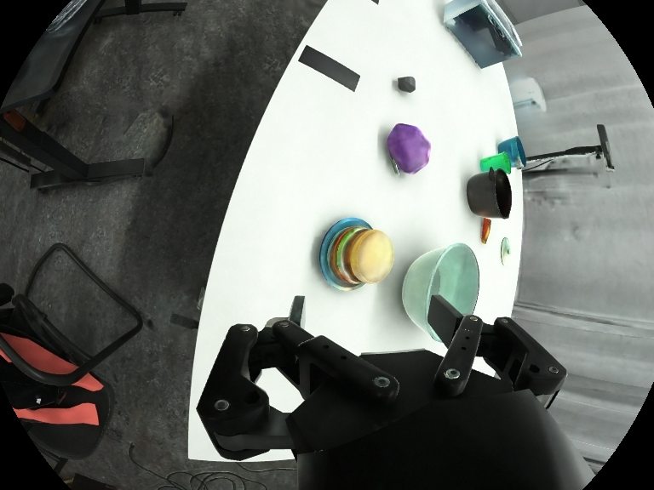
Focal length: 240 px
farther from lens, the point at x=289, y=246 or the black toy cooking pot at x=487, y=185: the black toy cooking pot at x=487, y=185
the chair at x=106, y=401 range from camera: 15.1 in
extra depth of the point at x=222, y=118 over the purple toy at x=416, y=145: 24.5 in
the point at x=405, y=151 depth value: 13.4 in
3D distance between the chair at x=106, y=401 and the point at x=488, y=387: 33.6 in
the point at x=549, y=95 range from camera: 27.5 in
proximity winner the point at x=220, y=358 vs the point at x=372, y=133: the point at x=220, y=358
